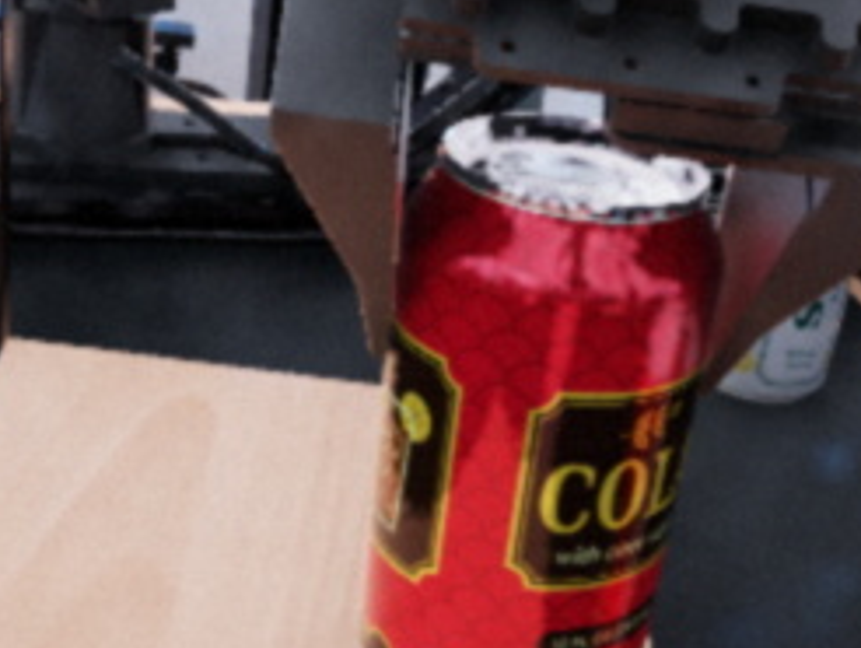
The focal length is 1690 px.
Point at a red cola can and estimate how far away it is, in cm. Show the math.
Pixel: (607, 243)
Edges: (382, 405), (689, 439)
Span in the image = sqrt((689 - 382)^2 + (439 - 405)^2) = 309 px
Actual span ≈ 6.3 cm
Depth = focal length * actual span / span in the image = 1690 * 6.3 / 309 = 34.5 cm
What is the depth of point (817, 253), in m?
0.308
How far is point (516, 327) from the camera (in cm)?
31.6
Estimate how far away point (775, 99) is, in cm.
27.3
